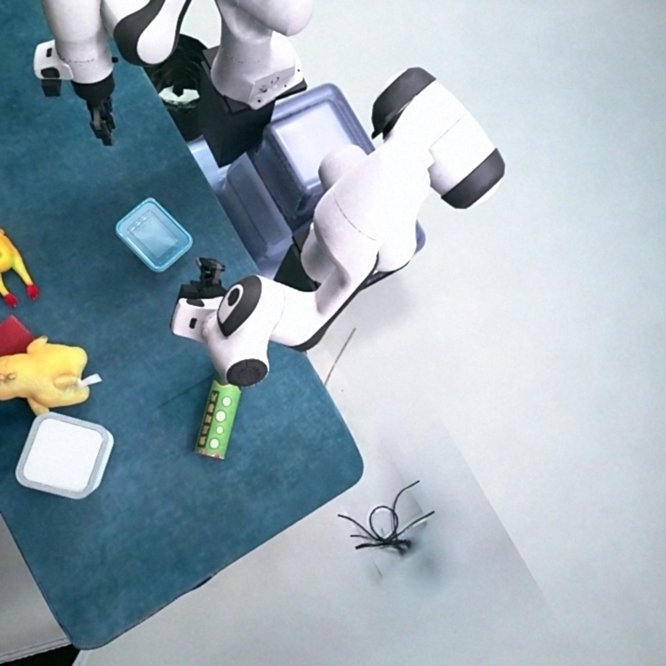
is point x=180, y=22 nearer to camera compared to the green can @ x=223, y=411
yes
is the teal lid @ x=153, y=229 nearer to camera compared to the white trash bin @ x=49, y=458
no
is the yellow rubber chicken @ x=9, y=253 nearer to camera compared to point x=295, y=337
no
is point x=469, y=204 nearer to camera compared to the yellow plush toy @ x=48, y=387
yes
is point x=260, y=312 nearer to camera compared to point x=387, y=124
no
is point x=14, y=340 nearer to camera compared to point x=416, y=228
yes
